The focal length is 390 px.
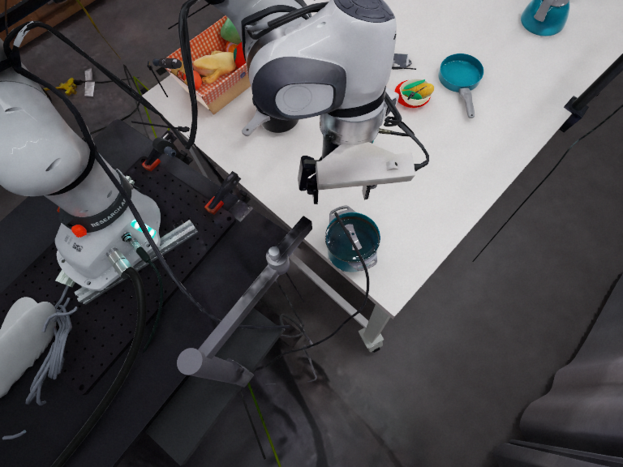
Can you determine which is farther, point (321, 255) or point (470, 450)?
point (470, 450)

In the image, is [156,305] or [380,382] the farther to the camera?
[380,382]

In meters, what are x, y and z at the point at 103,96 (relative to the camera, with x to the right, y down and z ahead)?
(-1.131, -0.743, 2.126)

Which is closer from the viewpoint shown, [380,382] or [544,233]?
[380,382]

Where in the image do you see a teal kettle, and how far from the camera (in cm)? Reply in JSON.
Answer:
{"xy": [534, 15], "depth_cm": 107.6}

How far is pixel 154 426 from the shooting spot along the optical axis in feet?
2.429

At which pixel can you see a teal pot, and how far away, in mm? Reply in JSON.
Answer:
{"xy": [347, 212], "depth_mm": 832}

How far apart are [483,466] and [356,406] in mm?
467

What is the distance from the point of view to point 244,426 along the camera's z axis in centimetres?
144.6

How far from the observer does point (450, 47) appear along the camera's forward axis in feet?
3.648

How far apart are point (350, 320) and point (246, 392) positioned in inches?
19.18

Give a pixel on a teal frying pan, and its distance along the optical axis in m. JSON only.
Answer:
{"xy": [465, 73], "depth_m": 1.066}

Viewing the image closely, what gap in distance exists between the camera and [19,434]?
687mm

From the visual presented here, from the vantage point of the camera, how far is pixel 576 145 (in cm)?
183.8

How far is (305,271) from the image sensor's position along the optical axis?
1.465m

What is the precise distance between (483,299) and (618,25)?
0.993m

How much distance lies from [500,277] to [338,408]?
83.9 cm

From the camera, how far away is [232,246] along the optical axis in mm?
858

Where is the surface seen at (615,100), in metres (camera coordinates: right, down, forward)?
(1.496, -0.657, 1.927)

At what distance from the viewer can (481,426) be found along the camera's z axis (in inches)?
55.16
